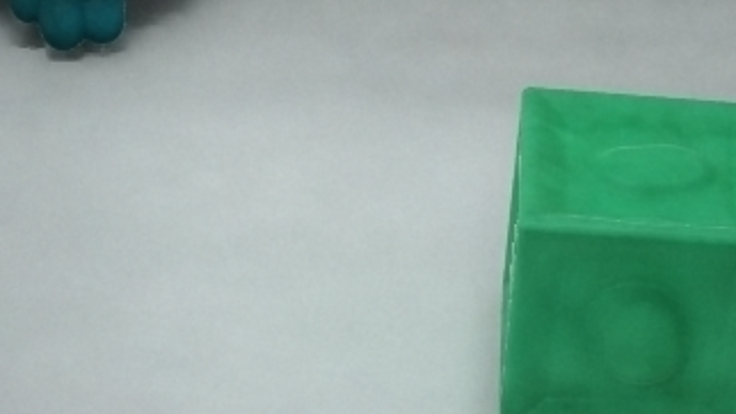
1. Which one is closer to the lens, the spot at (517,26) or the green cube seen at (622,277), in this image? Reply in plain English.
In the comparison between the spot at (517,26) and the green cube seen at (622,277), the closer to the camera is the green cube seen at (622,277).
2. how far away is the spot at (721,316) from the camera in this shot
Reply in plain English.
The depth of the spot at (721,316) is 0.772 m.
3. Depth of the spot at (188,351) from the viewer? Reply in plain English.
The camera depth at the spot at (188,351) is 0.808 m.
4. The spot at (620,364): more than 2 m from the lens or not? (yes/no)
no
